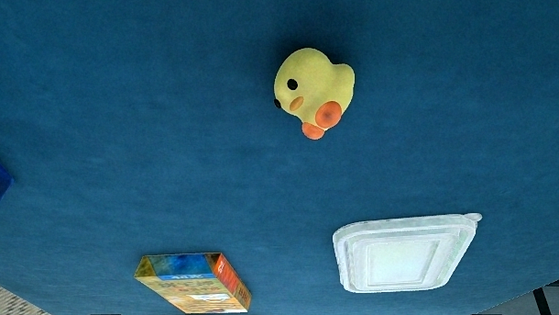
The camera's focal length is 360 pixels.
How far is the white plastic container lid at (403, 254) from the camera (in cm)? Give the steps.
Actual size ≈ 12.1 cm
Endpoints: (337, 260), (466, 249)
Size in pixels = √((466 - 337)² + (260 - 249)²) = 129 px
Depth = focal length · actual size / size in pixels = 360 · 12.1 / 129 = 33.8 cm
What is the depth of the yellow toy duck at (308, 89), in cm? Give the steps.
Actual size ≈ 3.4 cm
Endpoints: (278, 71), (344, 111)
Size in pixels = √((344 - 278)² + (111 - 71)²) = 77 px
Depth = focal length · actual size / size in pixels = 360 · 3.4 / 77 = 15.9 cm
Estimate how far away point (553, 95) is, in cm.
18.7
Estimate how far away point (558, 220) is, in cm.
30.6
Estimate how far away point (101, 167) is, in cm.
24.4
